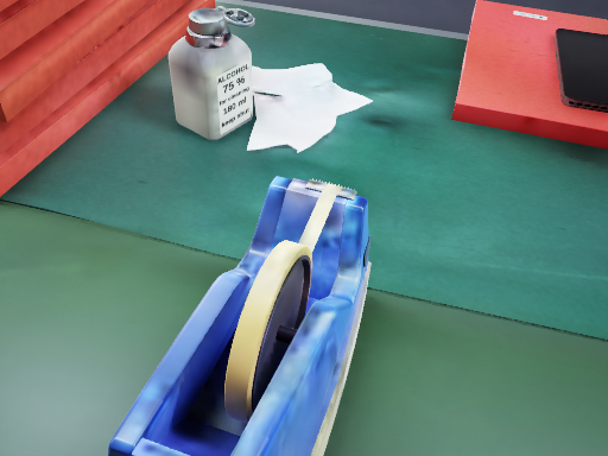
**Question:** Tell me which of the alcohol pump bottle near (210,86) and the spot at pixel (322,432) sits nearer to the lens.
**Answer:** The spot at pixel (322,432)

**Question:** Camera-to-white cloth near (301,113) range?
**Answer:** 56.5 cm

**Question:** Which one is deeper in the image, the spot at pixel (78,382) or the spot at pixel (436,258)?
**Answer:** The spot at pixel (436,258)

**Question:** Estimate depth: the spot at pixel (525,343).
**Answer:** 37.9 cm

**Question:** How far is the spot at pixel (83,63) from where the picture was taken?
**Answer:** 51.8 cm

